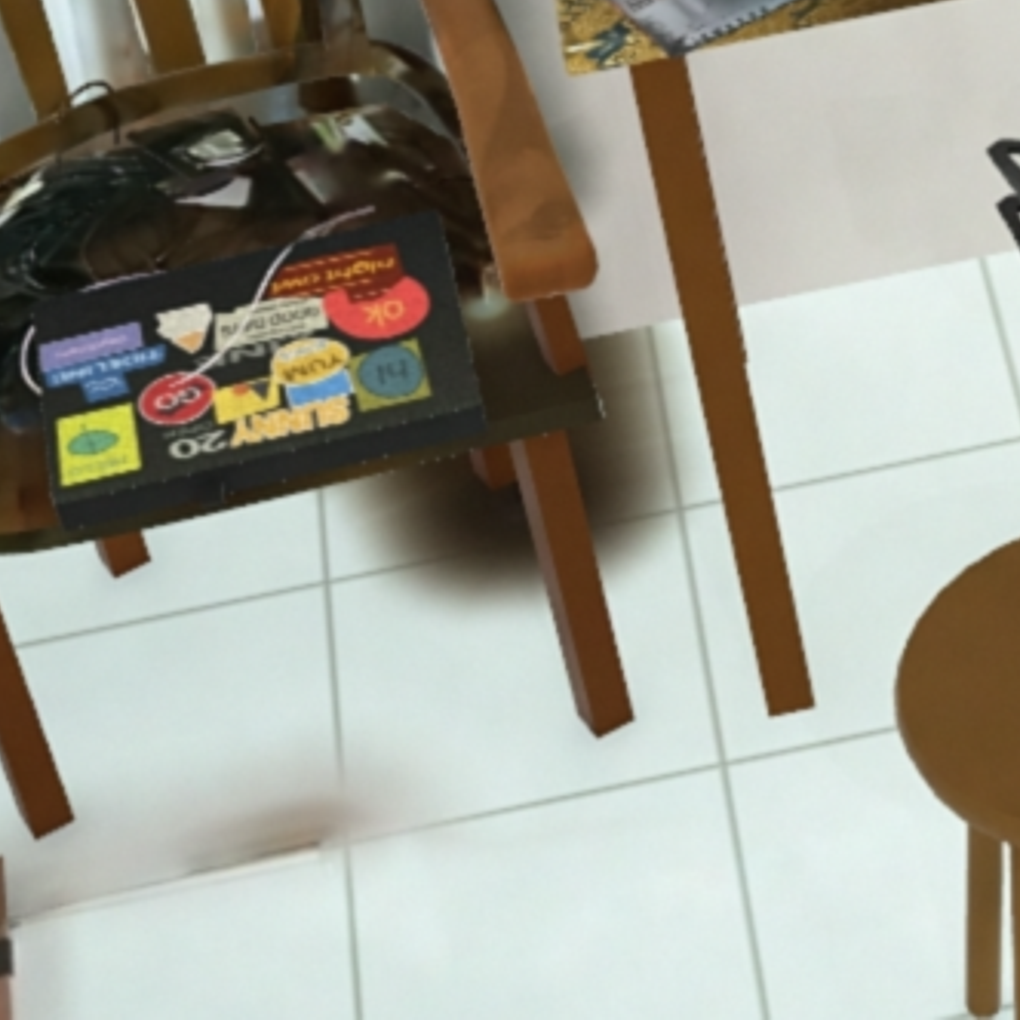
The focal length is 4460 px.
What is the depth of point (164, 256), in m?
3.697
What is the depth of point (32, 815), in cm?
370.4
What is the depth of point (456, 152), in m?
3.762
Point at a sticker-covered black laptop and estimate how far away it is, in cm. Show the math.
Pixel: (330, 391)
Opposite edges: (43, 423), (463, 326)
Apparent span = sqrt((463 - 43)^2 + (423 - 326)^2) = 431 px
Actual span: about 33.5 cm
Distance from the camera = focal length * actual span / apparent span = 4460 * 33.5 / 431 = 346.7 cm
